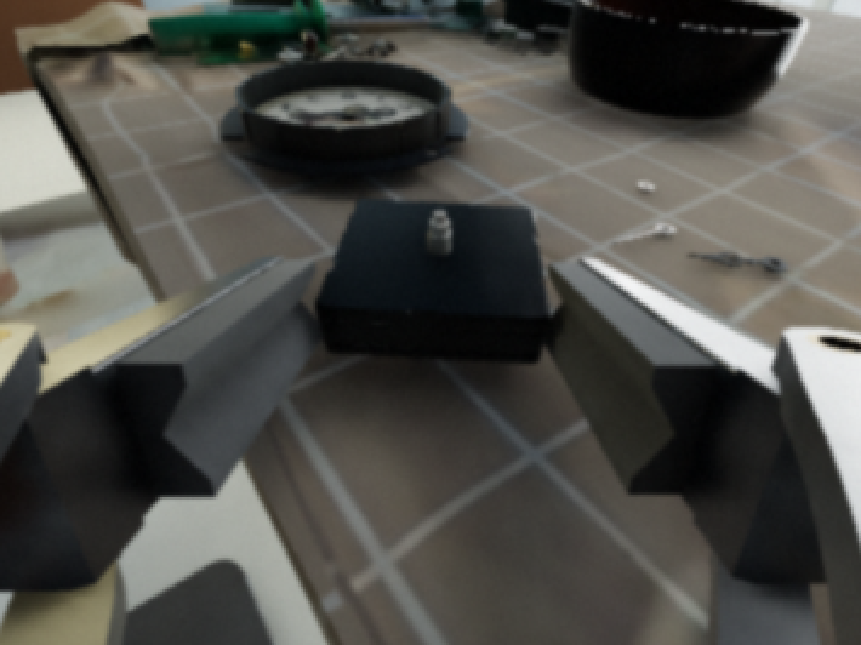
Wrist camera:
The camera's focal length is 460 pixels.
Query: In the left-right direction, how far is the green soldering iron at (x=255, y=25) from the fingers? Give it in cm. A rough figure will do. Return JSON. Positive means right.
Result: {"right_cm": -13}
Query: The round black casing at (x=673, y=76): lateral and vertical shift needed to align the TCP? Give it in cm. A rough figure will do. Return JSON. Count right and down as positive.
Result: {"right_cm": 13, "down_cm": -7}
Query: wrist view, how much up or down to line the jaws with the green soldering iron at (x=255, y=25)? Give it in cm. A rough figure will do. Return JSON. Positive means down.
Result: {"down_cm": -12}
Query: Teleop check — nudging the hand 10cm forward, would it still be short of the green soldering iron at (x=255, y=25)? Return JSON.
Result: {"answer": true}
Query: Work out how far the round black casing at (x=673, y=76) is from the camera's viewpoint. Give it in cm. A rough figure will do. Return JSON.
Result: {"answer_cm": 25}
